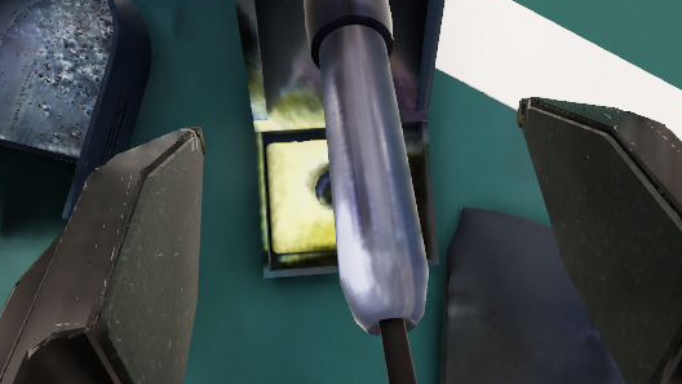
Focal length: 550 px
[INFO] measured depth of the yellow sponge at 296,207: 24.3 centimeters
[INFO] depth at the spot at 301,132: 25.0 centimeters
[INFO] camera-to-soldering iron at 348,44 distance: 12.1 centimeters
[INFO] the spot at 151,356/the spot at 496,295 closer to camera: the spot at 151,356
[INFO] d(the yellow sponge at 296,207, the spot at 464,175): 7.9 centimeters
